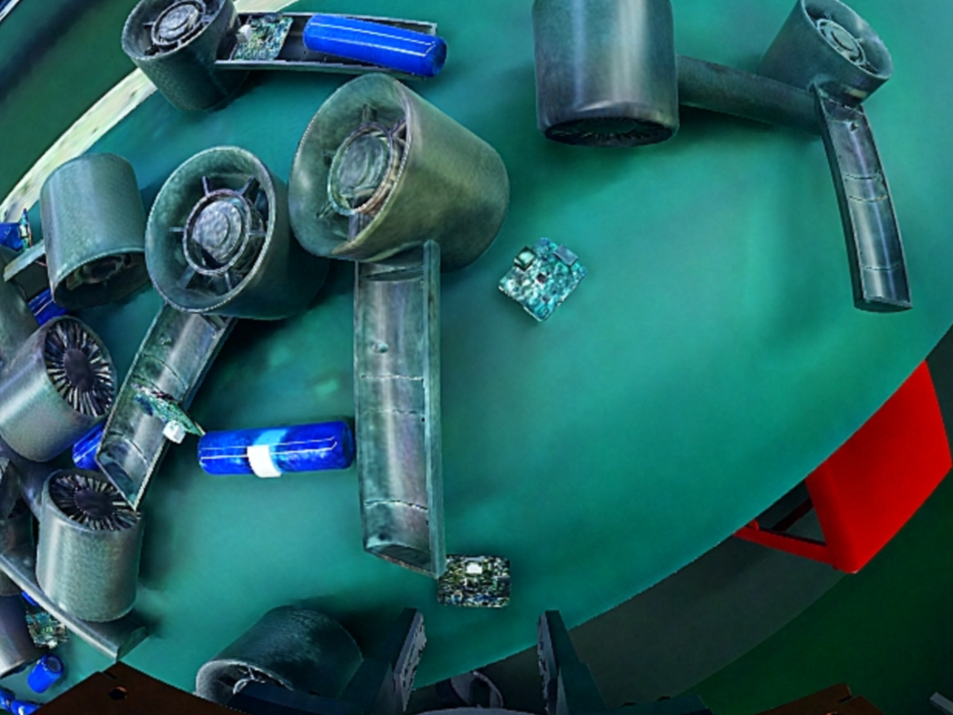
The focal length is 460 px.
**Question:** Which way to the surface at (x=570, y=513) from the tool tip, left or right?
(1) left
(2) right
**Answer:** (2)

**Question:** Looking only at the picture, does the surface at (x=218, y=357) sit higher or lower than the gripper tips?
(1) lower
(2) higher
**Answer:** (2)

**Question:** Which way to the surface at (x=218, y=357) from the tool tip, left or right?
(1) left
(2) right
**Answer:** (1)

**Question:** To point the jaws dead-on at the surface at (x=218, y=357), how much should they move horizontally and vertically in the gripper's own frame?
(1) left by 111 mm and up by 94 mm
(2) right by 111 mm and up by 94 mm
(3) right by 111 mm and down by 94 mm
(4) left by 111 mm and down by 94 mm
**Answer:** (1)

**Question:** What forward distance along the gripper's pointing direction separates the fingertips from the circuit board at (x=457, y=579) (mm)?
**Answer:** 19 mm.

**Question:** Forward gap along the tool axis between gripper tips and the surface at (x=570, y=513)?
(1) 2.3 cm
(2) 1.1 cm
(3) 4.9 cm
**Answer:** (1)

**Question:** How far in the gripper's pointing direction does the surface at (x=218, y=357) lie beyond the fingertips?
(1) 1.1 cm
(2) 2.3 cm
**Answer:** (2)

